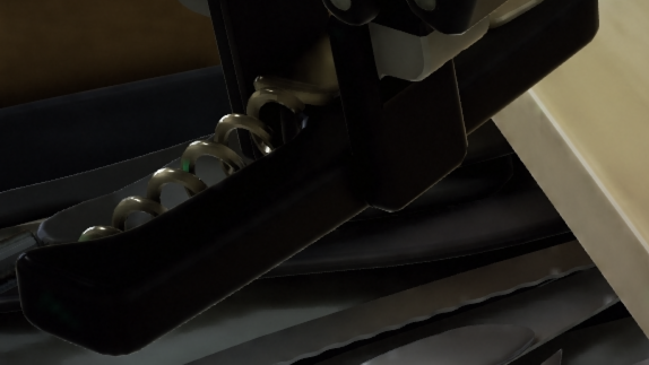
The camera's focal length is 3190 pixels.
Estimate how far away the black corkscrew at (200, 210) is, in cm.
53.2
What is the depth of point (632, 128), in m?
0.651
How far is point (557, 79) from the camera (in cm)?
66.9
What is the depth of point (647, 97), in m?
0.662
